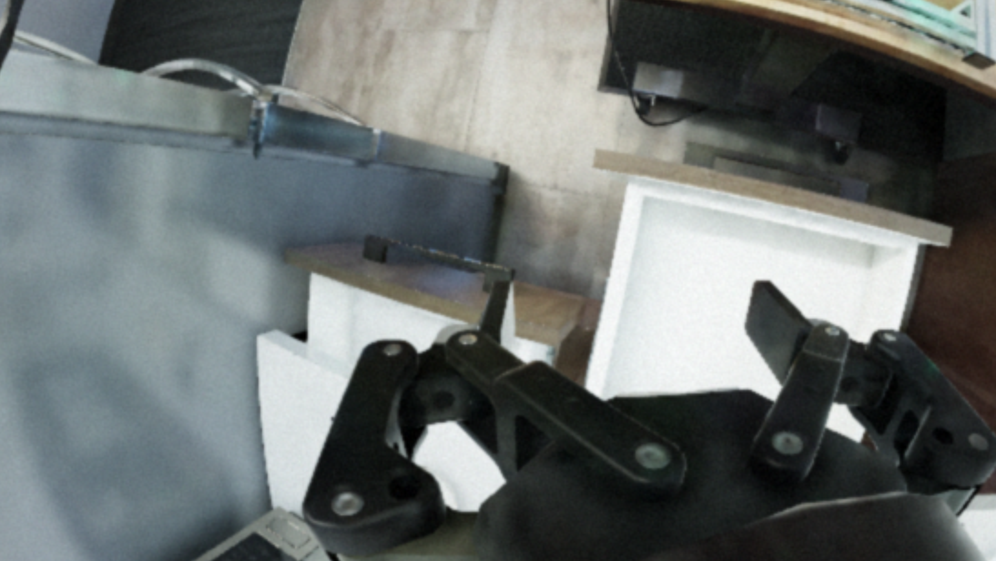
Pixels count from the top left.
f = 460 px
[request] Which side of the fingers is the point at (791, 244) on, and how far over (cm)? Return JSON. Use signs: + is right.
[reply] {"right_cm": 24.8}
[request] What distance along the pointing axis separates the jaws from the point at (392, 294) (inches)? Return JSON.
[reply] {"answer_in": 11.6}
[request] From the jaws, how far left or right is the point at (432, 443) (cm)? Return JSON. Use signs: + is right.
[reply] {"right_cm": -16.0}
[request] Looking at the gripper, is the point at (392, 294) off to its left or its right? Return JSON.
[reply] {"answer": "left"}
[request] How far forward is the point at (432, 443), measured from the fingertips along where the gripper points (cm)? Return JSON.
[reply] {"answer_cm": 19.5}
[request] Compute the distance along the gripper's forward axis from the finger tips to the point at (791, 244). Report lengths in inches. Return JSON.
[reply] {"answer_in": 11.7}
